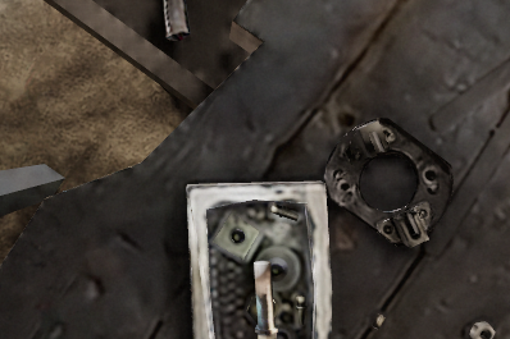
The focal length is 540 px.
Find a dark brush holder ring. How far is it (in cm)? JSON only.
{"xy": [415, 219], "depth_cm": 19.0}
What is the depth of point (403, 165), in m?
0.20
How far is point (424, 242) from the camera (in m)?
0.20
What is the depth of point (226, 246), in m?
0.19
